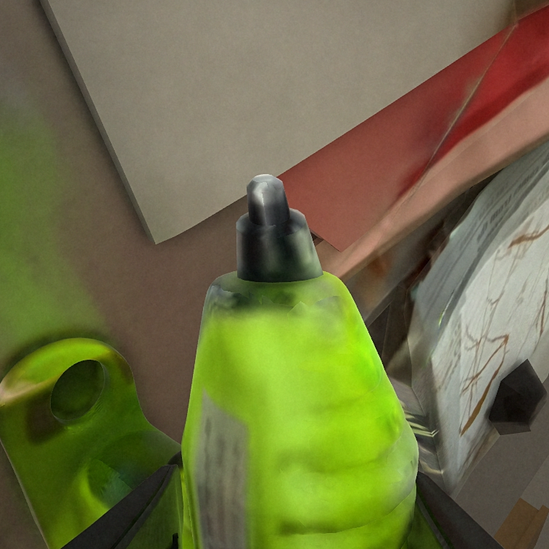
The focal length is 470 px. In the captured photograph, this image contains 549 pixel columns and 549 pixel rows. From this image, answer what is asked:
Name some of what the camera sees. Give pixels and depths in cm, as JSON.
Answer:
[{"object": "black faceted block", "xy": [523, 387], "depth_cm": 49.3}]

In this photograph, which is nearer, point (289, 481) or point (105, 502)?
point (289, 481)

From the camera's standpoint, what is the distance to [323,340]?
0.069 m

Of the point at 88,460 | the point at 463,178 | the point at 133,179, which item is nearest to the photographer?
the point at 133,179

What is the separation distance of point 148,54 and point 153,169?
0.110 ft

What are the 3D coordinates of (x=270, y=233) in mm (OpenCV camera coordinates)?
(-1, -6, 71)

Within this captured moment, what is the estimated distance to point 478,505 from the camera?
32.50 inches

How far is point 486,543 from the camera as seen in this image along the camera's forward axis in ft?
0.213

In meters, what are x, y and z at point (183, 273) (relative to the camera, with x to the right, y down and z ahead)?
(-0.036, 0.000, 0.184)

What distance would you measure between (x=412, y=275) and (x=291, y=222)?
0.798ft

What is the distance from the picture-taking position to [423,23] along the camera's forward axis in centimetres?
20.0

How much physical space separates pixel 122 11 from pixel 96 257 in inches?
2.94

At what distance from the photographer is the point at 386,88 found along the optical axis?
7.96 inches

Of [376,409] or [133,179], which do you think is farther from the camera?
[133,179]

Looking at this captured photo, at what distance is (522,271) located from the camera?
1.481ft

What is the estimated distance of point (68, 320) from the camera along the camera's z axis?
158mm

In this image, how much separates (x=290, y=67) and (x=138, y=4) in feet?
0.192

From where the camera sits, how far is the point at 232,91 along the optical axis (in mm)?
155
